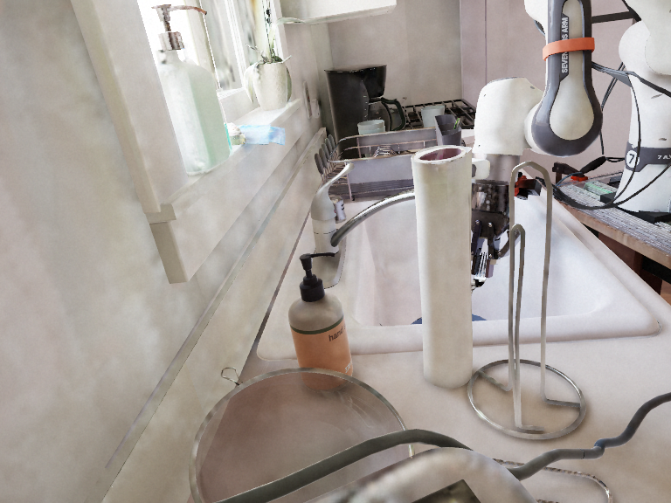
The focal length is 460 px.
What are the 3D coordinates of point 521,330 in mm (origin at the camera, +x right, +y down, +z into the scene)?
(248, 105, 601)

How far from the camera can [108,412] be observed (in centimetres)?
41.0

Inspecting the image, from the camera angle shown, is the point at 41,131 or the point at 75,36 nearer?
the point at 41,131

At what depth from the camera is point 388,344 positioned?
2.044 feet

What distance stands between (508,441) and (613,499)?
0.100 m

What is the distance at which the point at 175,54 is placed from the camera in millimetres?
572

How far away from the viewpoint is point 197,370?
0.547 metres

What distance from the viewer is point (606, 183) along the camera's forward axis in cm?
118.8

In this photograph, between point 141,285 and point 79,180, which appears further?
point 141,285

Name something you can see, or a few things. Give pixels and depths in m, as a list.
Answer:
- potted plant (270, 81): 1.099 m
- white paper towel roll (439, 282): 0.490 m
- black coffee maker (351, 107): 1.573 m
- faucet lever (322, 204): 0.849 m
- large green soap dispenser (187, 84): 0.556 m

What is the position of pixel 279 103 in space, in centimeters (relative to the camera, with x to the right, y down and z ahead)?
(-13.9, -36.7, 113.2)

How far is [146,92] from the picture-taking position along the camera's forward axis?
48.7 centimetres

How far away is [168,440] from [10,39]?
379 millimetres

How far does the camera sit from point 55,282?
36.3 cm

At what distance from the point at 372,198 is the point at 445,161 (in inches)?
31.44

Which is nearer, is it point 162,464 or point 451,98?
point 162,464

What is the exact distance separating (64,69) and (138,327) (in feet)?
0.807

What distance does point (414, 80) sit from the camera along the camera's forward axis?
8.292 ft
